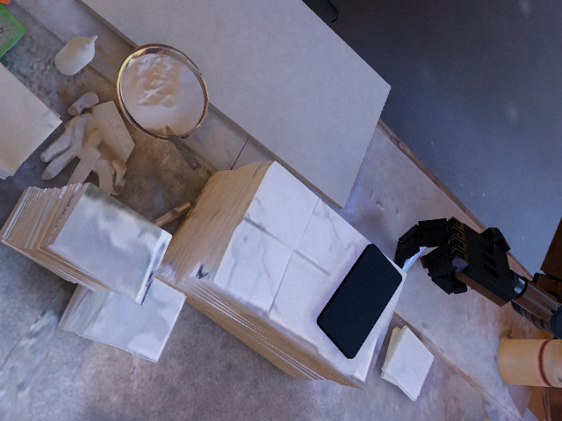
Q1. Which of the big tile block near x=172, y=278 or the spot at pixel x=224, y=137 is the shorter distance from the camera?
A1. the big tile block near x=172, y=278

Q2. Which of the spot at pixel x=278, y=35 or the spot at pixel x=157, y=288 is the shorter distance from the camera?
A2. the spot at pixel x=157, y=288

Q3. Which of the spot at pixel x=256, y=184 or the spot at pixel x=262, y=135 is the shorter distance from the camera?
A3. the spot at pixel x=256, y=184

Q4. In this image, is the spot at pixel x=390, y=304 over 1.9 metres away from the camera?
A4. no

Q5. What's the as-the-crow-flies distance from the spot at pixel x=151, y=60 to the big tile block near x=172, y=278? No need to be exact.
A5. 0.33 metres

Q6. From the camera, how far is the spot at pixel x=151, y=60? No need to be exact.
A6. 0.99 metres

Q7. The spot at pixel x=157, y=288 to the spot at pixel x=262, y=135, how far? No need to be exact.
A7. 0.38 metres

